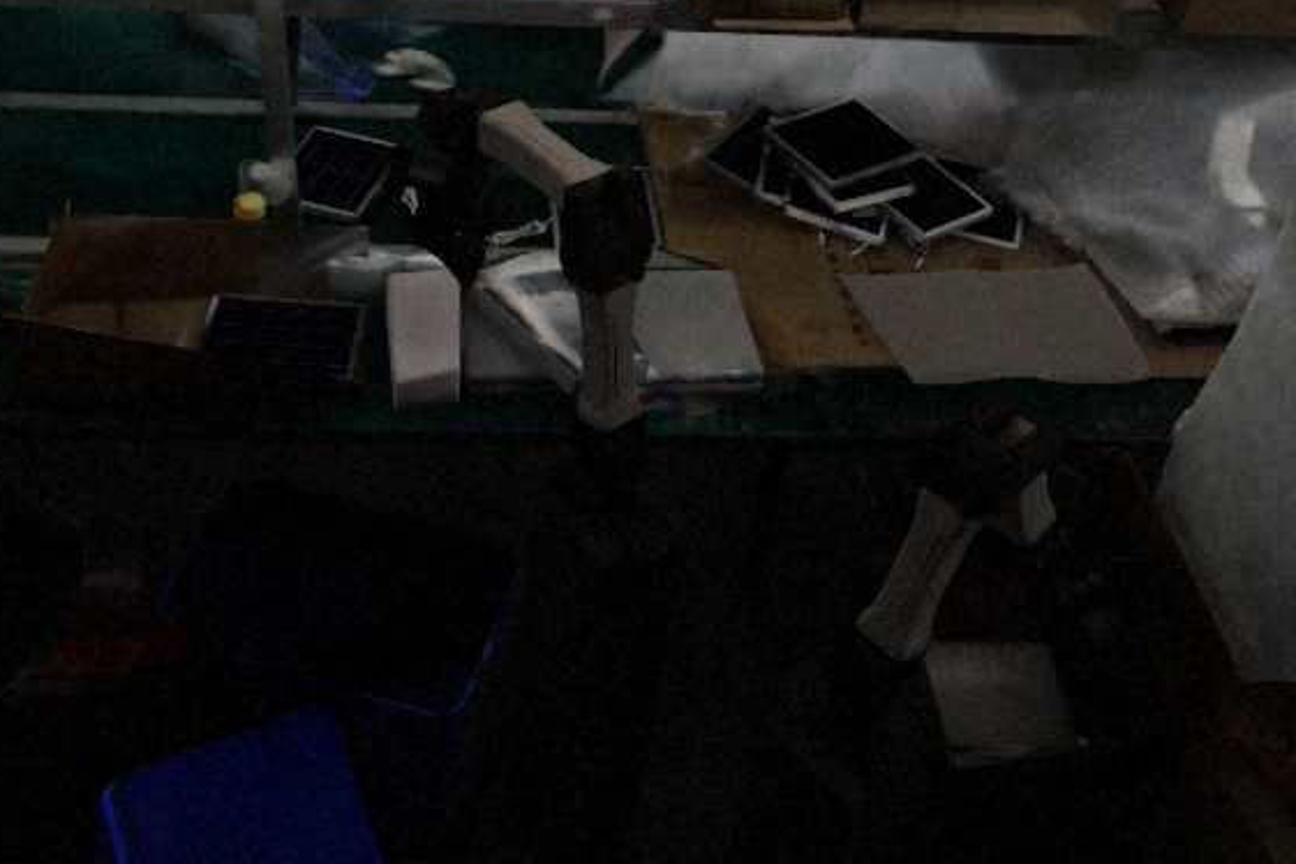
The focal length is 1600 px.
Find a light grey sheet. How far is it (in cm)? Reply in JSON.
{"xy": [978, 315], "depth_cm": 238.5}
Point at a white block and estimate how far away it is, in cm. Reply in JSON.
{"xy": [435, 343], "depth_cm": 217.4}
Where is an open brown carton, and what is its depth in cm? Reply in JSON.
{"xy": [109, 273], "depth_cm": 228.3}
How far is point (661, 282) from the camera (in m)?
2.354
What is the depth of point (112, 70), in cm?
279.0
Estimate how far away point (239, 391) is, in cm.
215.0
